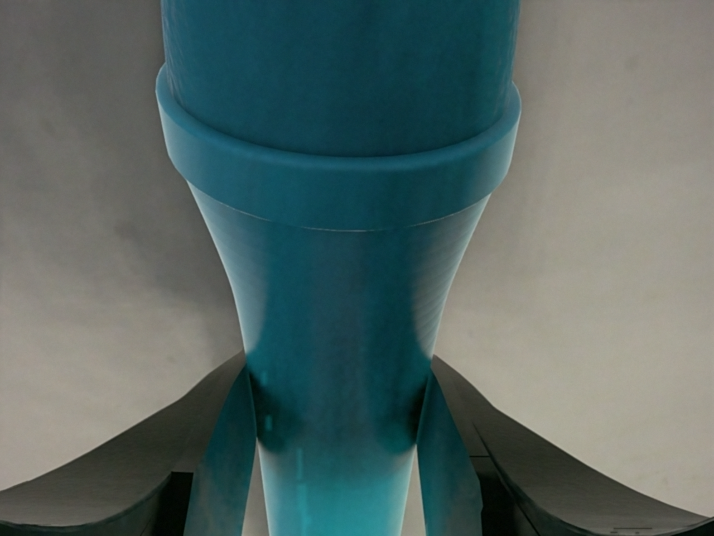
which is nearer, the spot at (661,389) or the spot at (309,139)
the spot at (309,139)
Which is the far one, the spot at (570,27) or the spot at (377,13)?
the spot at (570,27)
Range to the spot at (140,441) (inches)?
about 3.6 in
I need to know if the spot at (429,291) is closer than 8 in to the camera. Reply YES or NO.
YES
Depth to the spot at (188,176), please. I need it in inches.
about 3.4 in
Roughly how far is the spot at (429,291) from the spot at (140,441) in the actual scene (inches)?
about 1.8 in
